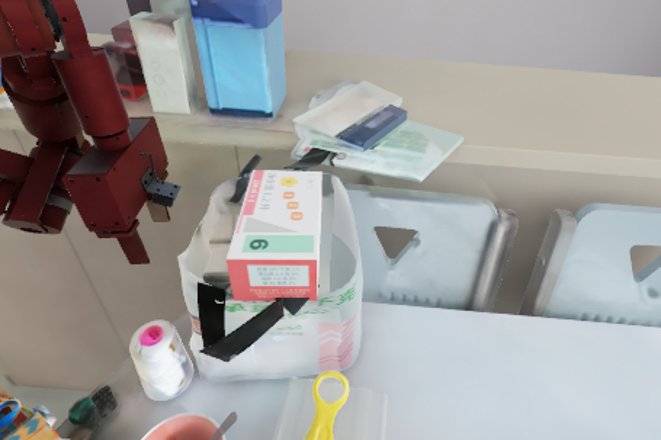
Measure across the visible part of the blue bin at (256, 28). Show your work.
Real span ≈ 14.2 cm
Edges: (199, 53), (282, 49)
Span in the image = sqrt((282 - 199)^2 + (53 - 49)^2) = 83 px
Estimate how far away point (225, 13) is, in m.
0.57
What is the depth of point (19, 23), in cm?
33.0
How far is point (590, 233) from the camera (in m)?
0.64
